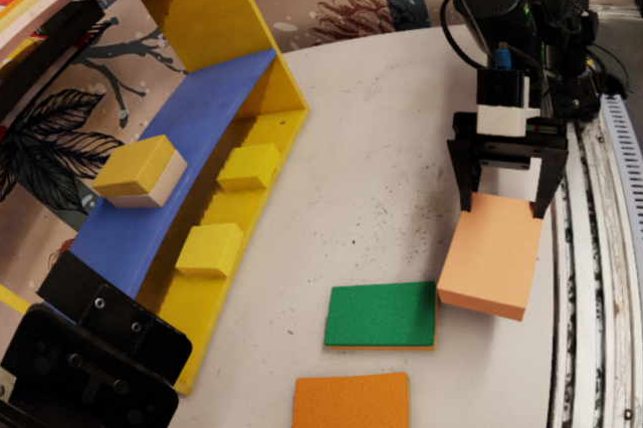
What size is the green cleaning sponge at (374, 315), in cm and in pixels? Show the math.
Actual span ≈ 11.5 cm
Edge pixels: (327, 315), (437, 315)
Apparent span = 437 − 327 = 110 px
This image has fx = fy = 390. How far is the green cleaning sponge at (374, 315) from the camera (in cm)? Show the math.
Depth = focal length × actual span / apparent span = 390 × 11.5 / 110 = 40.8 cm
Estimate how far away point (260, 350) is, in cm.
42.8
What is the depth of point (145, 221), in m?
0.398
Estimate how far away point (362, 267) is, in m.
0.450
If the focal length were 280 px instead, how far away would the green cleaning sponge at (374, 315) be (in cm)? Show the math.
Depth = focal length × actual span / apparent span = 280 × 11.5 / 110 = 29.3 cm
